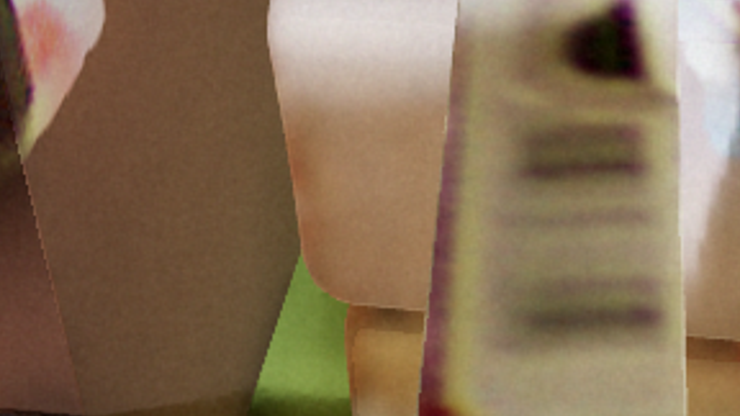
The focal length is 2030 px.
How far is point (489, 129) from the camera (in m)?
0.16
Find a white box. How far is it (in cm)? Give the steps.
Pixel: (540, 124)
Edge pixels: (434, 232), (683, 232)
Size in the image = 683 - 434 = 249 px
Real size ≈ 1.9 cm
Depth = focal length * real size / size in the image = 2030 * 1.9 / 249 = 15.5 cm
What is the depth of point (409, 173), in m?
0.25
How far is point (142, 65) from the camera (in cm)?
30.6
